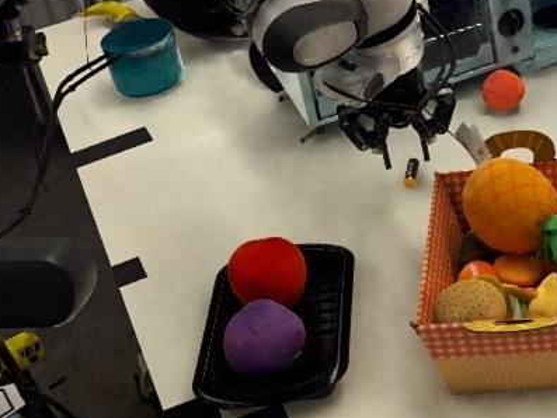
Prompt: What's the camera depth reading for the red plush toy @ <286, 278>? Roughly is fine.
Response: Roughly 128 centimetres from the viewpoint.

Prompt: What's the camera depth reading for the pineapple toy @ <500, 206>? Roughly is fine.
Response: Approximately 118 centimetres.

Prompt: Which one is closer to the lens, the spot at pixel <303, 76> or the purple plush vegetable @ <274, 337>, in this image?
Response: Going with the purple plush vegetable @ <274, 337>.

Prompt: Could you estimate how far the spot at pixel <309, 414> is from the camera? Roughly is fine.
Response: 118 centimetres.

